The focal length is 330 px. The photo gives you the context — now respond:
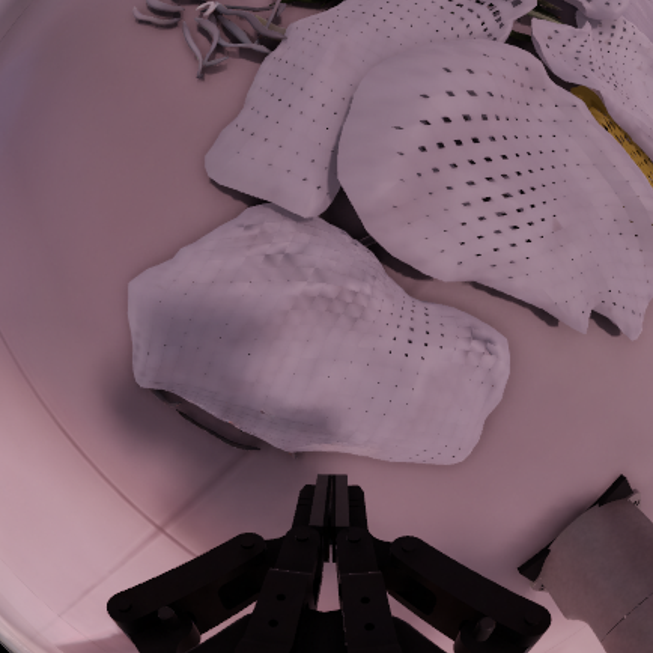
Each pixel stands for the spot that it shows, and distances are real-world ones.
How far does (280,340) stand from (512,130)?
0.221 meters

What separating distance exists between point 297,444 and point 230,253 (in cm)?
14.5

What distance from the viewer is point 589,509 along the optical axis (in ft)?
0.814

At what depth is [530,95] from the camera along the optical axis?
0.169 meters

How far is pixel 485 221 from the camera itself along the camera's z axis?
0.190 meters

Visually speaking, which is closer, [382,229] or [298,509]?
[298,509]

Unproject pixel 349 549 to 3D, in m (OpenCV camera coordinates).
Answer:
(0.007, 0.073, 0.089)

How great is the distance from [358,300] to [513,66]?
0.673 ft

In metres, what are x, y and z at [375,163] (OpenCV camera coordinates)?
(0.026, -0.089, 0.162)

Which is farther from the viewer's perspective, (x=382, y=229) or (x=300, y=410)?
(x=300, y=410)

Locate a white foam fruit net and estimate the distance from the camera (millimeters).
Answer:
[288, 267], 203 millimeters

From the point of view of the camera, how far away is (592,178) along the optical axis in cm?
17.7

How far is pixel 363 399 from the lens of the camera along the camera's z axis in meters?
0.216

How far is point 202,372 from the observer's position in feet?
0.728

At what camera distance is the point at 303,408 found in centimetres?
22.0

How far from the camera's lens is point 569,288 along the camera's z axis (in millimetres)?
192

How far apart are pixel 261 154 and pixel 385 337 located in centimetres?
14.6

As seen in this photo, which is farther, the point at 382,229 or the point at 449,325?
the point at 449,325
